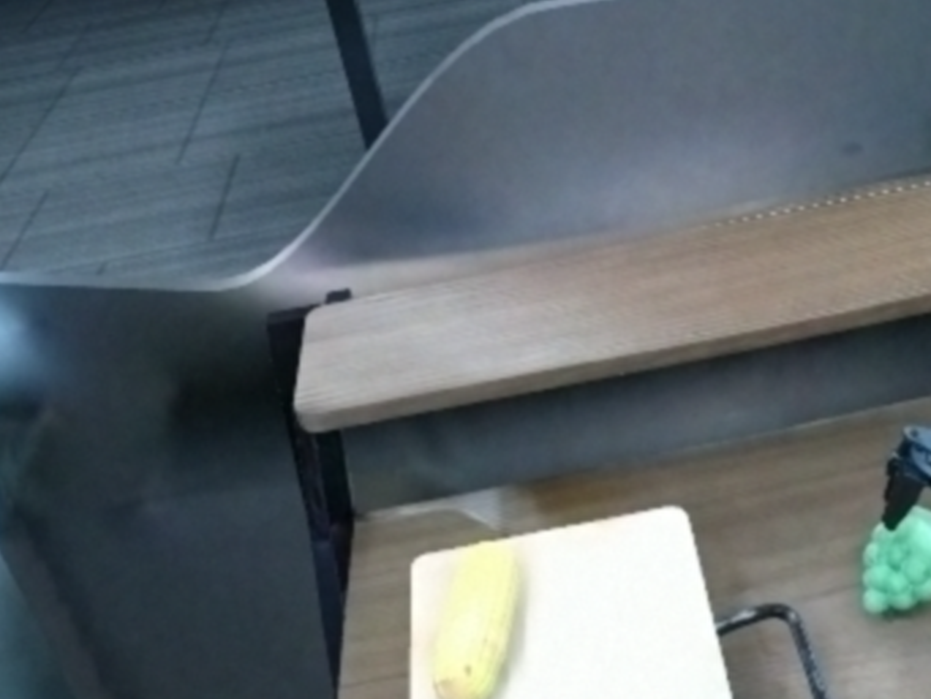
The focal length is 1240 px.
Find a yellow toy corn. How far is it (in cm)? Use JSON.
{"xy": [472, 684], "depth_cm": 57.6}
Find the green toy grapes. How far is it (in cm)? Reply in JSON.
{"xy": [905, 558], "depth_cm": 73.5}
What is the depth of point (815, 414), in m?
1.07
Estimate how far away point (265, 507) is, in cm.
119.5
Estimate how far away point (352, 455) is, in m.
1.12
